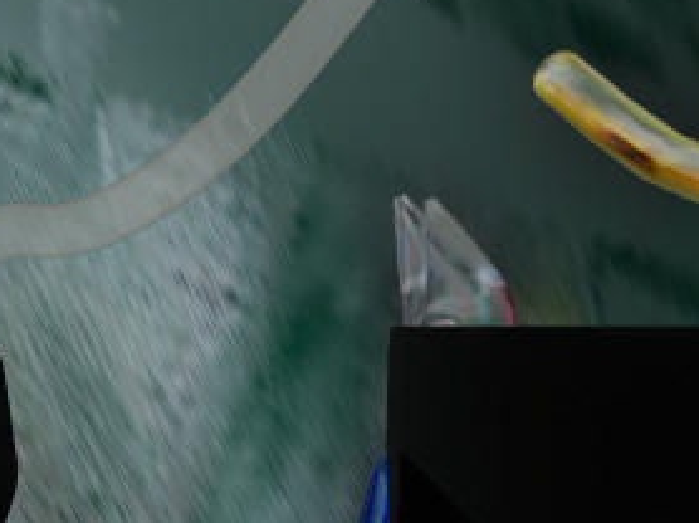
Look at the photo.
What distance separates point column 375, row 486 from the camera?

It's roughly 5.8 in from the lens.

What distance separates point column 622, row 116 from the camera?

It's roughly 5.4 in from the lens.

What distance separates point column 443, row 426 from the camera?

It's roughly 2.0 in from the lens.

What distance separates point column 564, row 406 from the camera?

It's roughly 1.2 in from the lens.

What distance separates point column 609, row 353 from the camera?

It's roughly 1.0 in from the lens.

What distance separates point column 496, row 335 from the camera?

It's roughly 1.5 in from the lens.

